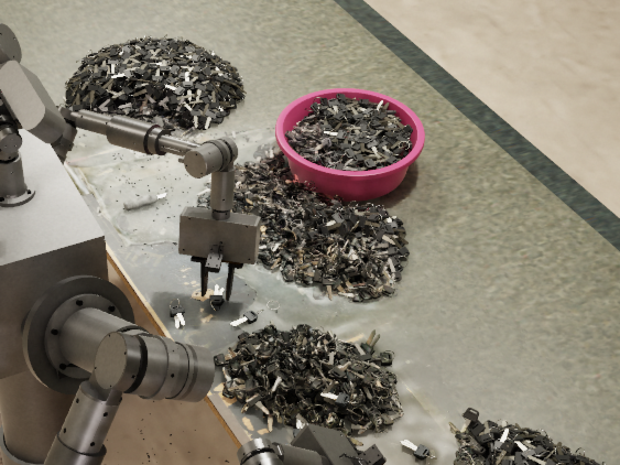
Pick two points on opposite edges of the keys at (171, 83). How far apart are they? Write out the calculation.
Physical span ≈ 39.2 cm
Opposite edges: (82, 64), (243, 99)
Span in the image = √((243 − 82)² + (99 − 64)²) = 165 px
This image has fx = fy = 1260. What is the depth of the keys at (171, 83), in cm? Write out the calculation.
Distance from the camera = focal length × physical span / span in the image = 1260 × 39.2 / 165 = 299.3 cm
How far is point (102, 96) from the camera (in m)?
2.944
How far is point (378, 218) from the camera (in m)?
2.639
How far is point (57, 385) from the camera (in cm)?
173.9
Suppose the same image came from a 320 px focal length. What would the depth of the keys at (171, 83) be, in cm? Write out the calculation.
Distance from the camera = focal length × physical span / span in the image = 320 × 39.2 / 165 = 76.0 cm
